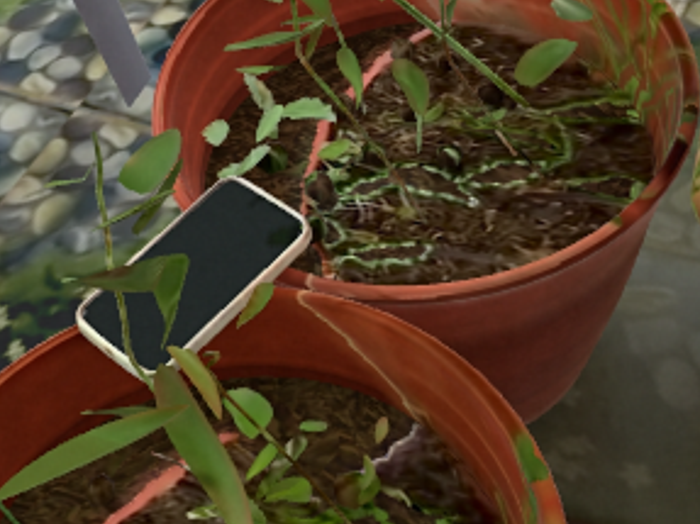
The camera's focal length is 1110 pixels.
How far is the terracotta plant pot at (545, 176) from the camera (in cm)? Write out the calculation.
Real size: about 34.5 cm
Opposite edges: (156, 85), (699, 85)
Size in pixels = 699 - 156 = 543 px
Distance from the camera = focal length * real size / size in pixels = 1110 * 34.5 / 543 = 70.5 cm
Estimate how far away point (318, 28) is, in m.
0.593
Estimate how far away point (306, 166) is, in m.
0.801
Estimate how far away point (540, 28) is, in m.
0.827
